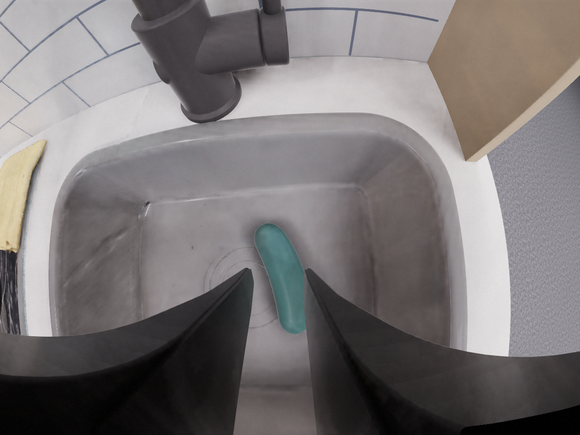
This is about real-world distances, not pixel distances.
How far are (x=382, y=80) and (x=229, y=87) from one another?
0.287 feet

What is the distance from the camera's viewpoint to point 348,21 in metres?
0.10

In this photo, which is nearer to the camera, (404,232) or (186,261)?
(404,232)

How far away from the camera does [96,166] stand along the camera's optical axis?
0.402ft

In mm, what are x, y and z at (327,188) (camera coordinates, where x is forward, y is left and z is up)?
(178, -27, 21)

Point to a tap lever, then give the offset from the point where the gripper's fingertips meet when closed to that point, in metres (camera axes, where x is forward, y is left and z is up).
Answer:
[275,32], offset (-0.026, 0.001, 0.096)

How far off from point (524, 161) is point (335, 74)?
1224 millimetres

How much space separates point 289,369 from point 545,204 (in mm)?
1298

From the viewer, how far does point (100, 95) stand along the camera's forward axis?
133mm

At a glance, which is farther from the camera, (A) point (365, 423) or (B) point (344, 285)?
(B) point (344, 285)

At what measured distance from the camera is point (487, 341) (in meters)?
0.09

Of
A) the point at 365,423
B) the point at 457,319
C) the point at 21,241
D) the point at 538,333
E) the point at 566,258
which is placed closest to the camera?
the point at 365,423

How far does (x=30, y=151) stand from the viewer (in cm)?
13.2

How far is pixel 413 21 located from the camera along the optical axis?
0.10 meters

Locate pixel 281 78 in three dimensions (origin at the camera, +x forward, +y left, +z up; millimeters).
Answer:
(129, 5, 81)

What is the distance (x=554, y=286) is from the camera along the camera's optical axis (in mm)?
625

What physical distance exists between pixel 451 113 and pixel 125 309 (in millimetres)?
261

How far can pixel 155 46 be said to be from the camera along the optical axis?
0.233 feet
